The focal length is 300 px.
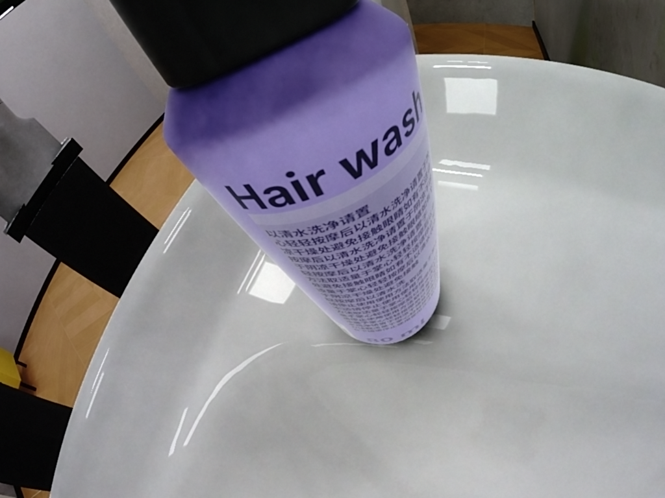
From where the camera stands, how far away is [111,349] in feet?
0.353

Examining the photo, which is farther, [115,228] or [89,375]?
[115,228]

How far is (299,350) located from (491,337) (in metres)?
0.073

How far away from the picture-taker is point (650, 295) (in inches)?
2.80

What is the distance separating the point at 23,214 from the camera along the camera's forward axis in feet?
0.863

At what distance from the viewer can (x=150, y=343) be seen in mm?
115

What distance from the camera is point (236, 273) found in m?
0.140

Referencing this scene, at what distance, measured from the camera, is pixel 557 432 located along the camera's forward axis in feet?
0.280

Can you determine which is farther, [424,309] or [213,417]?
[213,417]

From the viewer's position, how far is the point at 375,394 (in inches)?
4.52

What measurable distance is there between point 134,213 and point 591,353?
55.4cm

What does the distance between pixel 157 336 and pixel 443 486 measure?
164 millimetres

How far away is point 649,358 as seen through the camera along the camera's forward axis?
6.1 cm

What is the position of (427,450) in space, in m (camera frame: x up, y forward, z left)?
(-0.097, 0.118, -0.046)

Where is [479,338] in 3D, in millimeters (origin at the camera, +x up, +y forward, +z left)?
(-31, 93, -51)

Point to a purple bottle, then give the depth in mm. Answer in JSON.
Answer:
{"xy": [315, 171], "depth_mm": 35}

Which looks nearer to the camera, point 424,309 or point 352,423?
point 424,309

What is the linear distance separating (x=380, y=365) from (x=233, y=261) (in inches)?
3.26
